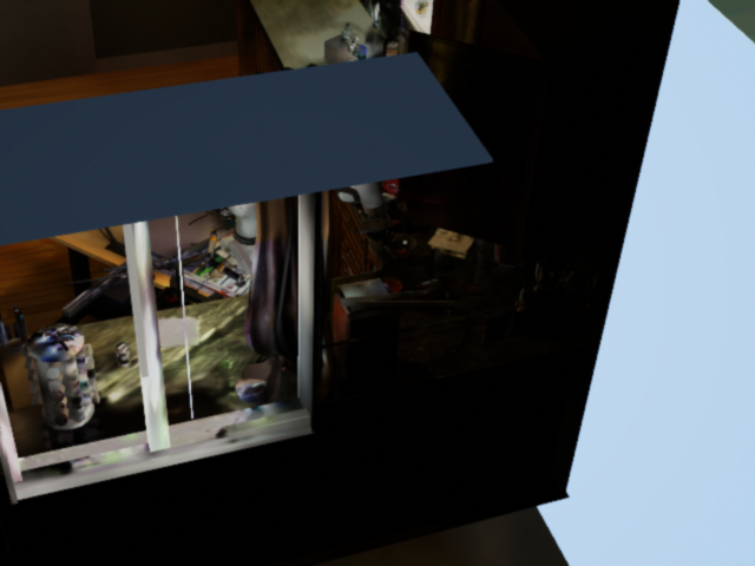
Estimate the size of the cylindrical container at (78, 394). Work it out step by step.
Physical size: about 37.9 cm
Edges: (51, 324), (72, 429)
Size in pixels = sqrt((72 - 51)^2 + (429 - 324)^2) = 107 px
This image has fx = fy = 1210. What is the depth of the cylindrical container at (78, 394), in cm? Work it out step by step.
Depth = focal length * physical size / size in pixels = 1210 * 37.9 / 107 = 428.6 cm
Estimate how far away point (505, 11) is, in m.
3.925
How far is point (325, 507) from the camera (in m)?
4.752
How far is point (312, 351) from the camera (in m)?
3.896
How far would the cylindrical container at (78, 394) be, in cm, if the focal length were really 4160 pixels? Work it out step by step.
Depth = focal length * physical size / size in pixels = 4160 * 37.9 / 107 = 1473.5 cm
